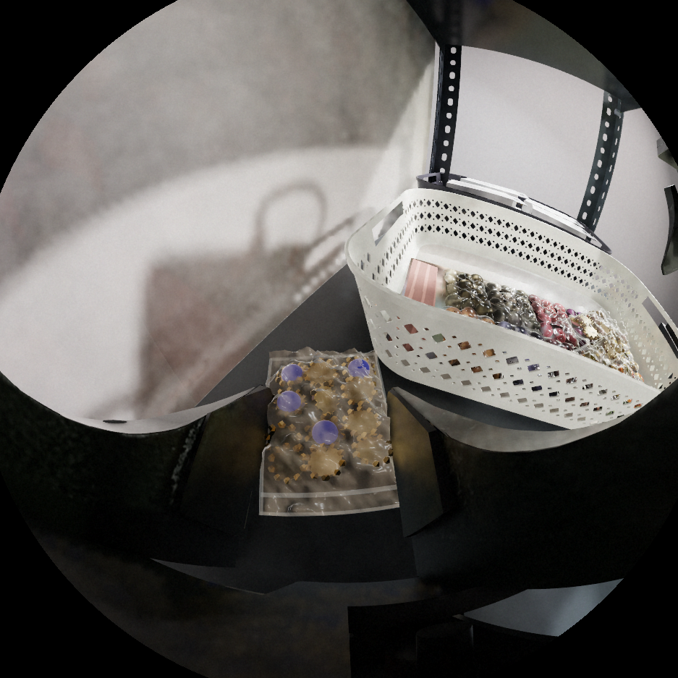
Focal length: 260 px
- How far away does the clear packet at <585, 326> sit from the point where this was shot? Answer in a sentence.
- Seen from the camera, the clear packet at <585, 326> lies at a depth of 13.8 cm.
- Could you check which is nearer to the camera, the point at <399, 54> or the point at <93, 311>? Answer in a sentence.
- Looking at the point at <399, 54> and the point at <93, 311>, what sits nearer the lens is the point at <93, 311>.
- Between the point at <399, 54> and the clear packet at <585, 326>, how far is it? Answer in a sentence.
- A string stretched from the clear packet at <585, 326> to the point at <399, 54> would measure 36.0 cm.
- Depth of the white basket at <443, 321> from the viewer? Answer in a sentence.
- The depth at the white basket at <443, 321> is 9.4 cm.
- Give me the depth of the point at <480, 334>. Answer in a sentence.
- Relative to the camera, the point at <480, 334> sits at a depth of 9.0 cm.
